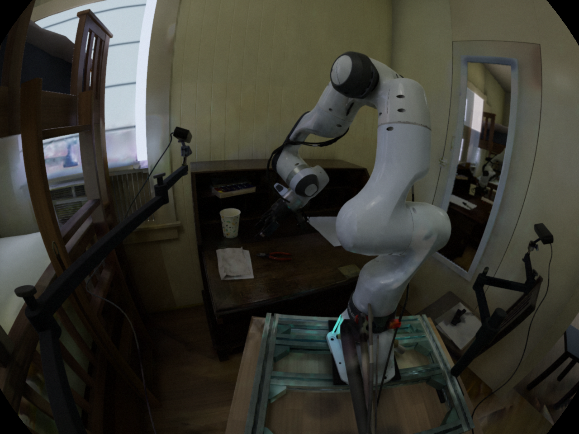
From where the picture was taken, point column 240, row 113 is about 120.3 centimetres away.
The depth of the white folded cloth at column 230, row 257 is 81.8 centimetres.
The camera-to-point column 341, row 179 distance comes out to 151.7 centimetres.
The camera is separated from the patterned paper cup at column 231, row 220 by 92.3 centimetres.
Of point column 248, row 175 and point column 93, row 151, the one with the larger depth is point column 248, row 175.
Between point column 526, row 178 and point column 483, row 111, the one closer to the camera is point column 526, row 178.
